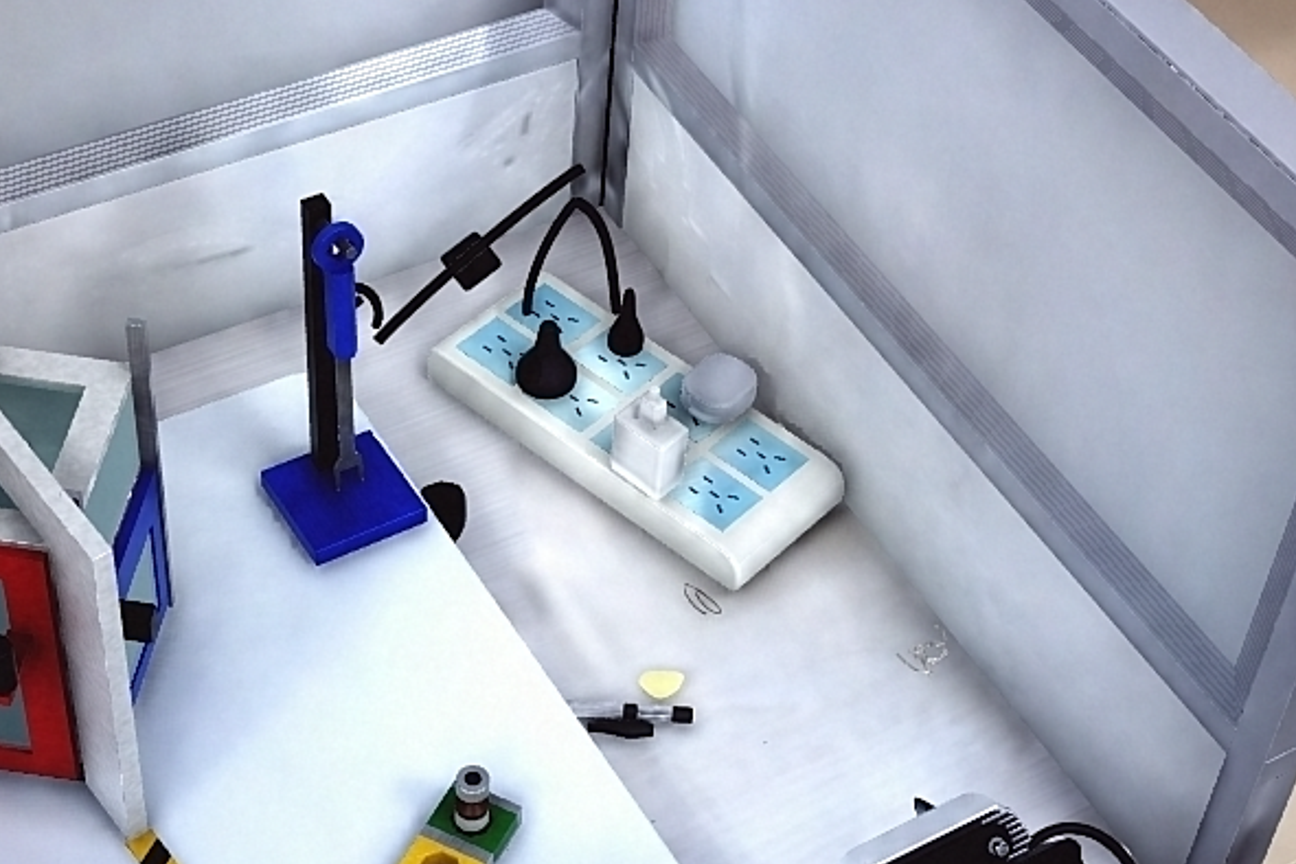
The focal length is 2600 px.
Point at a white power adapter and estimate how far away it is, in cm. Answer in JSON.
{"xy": [641, 452], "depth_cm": 143.1}
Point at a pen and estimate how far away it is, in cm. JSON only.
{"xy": [628, 722], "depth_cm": 136.9}
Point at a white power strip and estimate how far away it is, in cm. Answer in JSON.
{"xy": [542, 358], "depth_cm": 148.6}
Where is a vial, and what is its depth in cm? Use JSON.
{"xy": [476, 819], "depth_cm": 122.8}
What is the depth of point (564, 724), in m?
1.302
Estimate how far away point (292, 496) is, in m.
1.378
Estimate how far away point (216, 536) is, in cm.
137.3
